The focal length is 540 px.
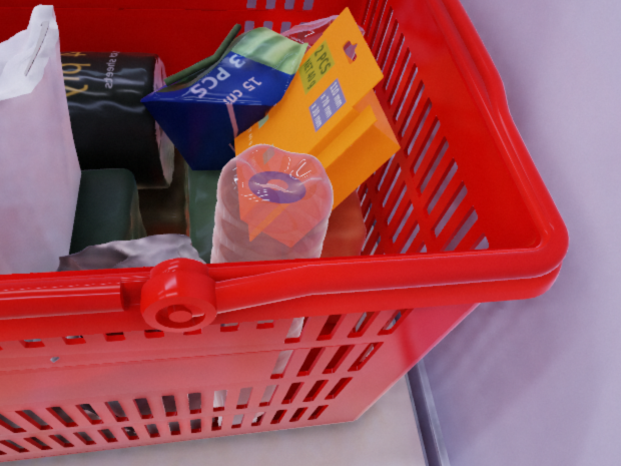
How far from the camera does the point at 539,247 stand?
0.642 feet

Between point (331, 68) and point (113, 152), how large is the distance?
0.512 feet

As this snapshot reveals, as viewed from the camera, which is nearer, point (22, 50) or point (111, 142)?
point (22, 50)

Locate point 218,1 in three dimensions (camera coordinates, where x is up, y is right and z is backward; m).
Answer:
(0.170, -0.067, -0.406)

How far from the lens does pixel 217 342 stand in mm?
230

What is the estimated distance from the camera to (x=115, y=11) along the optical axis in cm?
40.3

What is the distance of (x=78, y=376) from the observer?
24.3cm

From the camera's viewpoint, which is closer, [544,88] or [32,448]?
[544,88]

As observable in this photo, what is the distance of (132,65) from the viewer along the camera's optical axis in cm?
36.8

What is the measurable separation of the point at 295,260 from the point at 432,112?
0.149m

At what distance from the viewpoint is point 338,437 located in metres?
0.385

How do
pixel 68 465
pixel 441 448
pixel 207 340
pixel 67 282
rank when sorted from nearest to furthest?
pixel 67 282
pixel 207 340
pixel 68 465
pixel 441 448

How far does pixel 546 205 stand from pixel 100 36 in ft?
1.148

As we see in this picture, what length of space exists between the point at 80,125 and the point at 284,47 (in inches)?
5.51

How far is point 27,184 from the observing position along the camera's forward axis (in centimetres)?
25.2

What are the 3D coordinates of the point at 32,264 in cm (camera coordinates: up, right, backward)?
(-1.6, -13.8, -27.7)

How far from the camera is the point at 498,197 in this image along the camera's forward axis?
229mm
